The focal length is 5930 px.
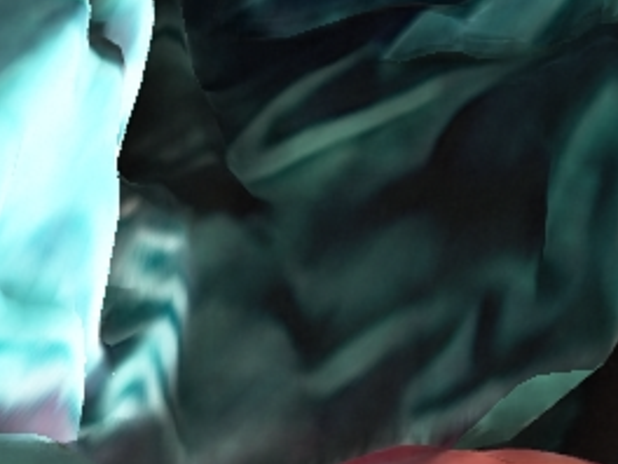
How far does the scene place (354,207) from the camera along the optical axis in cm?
116.6

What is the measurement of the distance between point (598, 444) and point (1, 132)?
143 mm

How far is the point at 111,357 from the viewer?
1.140m

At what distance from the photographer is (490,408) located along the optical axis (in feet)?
3.797

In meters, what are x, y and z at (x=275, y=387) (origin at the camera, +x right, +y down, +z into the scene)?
(-0.007, 0.030, 1.146)

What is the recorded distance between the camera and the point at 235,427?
1142mm

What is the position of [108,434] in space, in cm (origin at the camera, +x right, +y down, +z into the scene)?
(-3.8, 3.9, 113.2)

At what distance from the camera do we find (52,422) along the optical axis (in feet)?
3.696

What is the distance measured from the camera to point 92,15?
116.1 cm

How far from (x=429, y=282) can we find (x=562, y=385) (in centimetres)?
3.6

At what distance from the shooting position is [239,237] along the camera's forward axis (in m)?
1.161

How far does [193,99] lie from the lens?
3.873ft

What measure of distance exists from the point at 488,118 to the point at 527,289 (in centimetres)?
3.6

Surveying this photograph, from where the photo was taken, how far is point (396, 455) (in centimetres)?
113.5

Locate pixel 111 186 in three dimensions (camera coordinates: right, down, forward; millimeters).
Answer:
(-38, -9, 1142)
